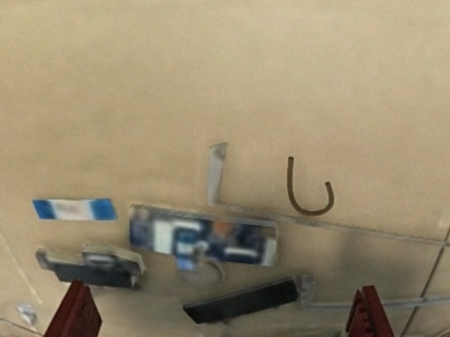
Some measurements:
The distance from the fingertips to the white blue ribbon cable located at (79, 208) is 8.0 centimetres.
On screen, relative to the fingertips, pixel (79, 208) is higher.
